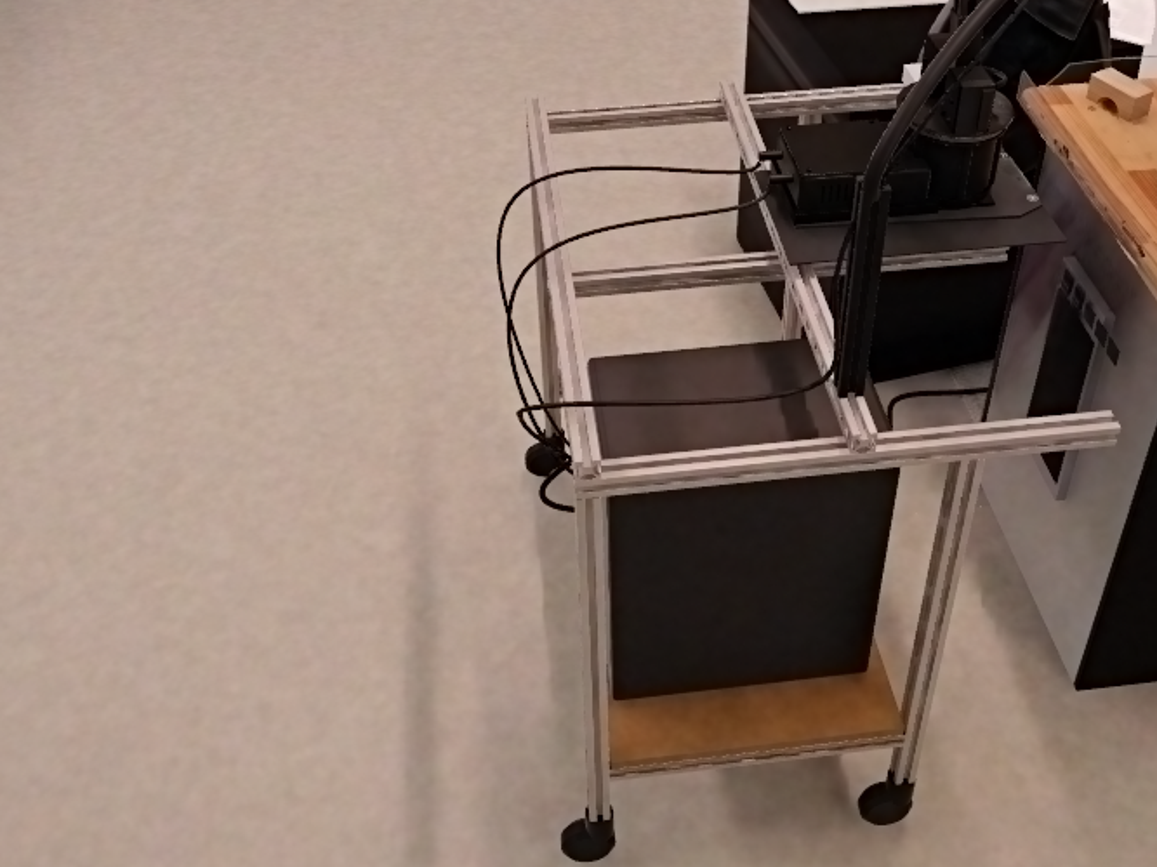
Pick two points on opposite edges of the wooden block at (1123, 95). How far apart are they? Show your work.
True size ≈ 6.9 cm
Opposite edges: (1091, 77), (1149, 111)
Size in the image = √((1149 - 1091)² + (111 - 77)²) = 67 px
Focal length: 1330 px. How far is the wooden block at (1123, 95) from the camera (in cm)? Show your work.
Distance from the camera = focal length · true size / size in the image = 1330 · 6.9 / 67 = 137.0 cm
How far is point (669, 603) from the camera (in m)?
1.19
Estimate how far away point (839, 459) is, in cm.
101.5
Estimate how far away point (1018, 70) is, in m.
1.55
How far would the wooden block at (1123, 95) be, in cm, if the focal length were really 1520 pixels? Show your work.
Distance from the camera = focal length · true size / size in the image = 1520 · 6.9 / 67 = 156.5 cm
